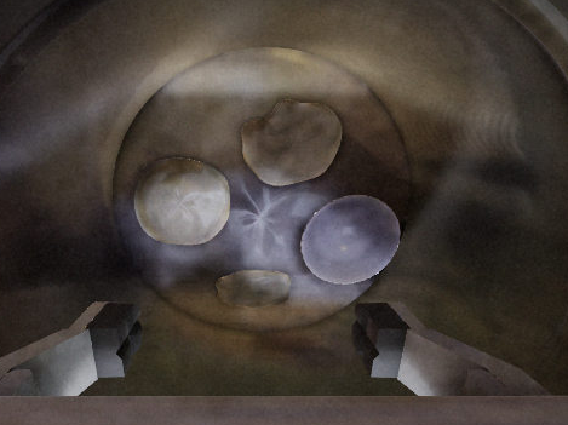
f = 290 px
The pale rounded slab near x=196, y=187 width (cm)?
14.7 cm.

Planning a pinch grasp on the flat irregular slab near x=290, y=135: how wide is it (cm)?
13.5 cm.

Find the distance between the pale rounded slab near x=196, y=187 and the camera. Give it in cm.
42.2 cm.

